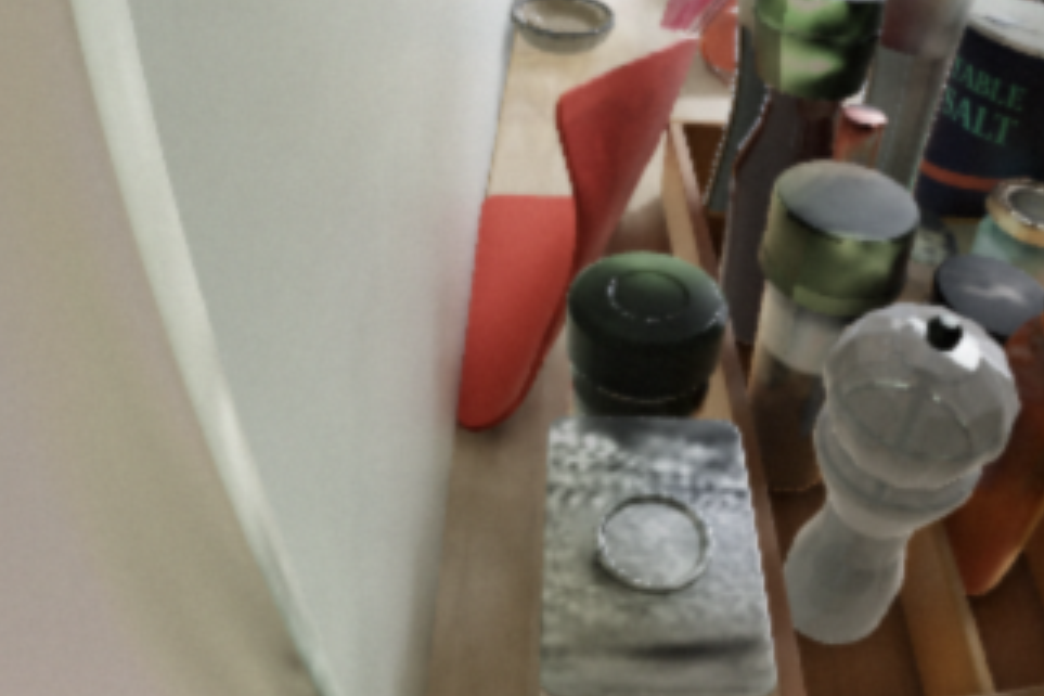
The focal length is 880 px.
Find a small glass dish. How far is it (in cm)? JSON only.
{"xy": [567, 14], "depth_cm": 72.6}
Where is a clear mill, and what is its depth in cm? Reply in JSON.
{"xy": [870, 443], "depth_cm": 22.0}
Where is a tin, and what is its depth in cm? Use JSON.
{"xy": [678, 678], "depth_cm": 18.2}
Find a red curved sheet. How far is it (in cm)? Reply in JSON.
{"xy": [518, 307], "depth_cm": 44.0}
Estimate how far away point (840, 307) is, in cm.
27.0
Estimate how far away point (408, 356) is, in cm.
25.3
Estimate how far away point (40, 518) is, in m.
0.108
